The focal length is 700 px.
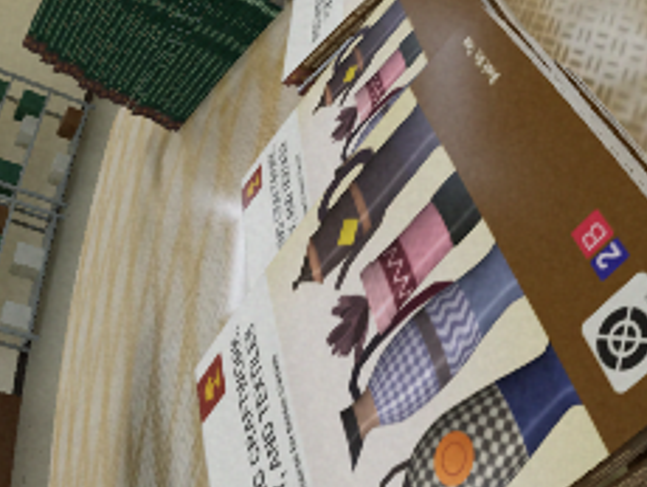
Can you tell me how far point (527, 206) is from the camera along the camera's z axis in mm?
236

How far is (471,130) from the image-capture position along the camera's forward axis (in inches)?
10.95

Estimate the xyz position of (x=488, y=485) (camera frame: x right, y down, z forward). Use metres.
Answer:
(0.051, 0.077, 0.208)

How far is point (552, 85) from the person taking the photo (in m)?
0.247

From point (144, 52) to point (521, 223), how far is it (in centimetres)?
74.5

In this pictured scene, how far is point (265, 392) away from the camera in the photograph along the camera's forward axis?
1.136ft

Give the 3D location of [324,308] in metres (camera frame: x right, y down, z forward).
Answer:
(0.001, 0.030, 0.324)

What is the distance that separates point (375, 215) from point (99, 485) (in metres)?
0.678

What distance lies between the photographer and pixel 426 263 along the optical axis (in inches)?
10.74

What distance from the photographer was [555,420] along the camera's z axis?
195 millimetres

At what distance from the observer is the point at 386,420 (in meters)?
0.261

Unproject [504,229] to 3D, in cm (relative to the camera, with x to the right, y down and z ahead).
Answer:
(6.4, -0.6, 24.2)

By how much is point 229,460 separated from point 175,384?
0.352m

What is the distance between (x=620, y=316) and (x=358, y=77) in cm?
35.2

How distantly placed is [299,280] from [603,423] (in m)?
0.198

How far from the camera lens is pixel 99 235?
4.004 feet

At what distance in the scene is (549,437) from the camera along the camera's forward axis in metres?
0.195
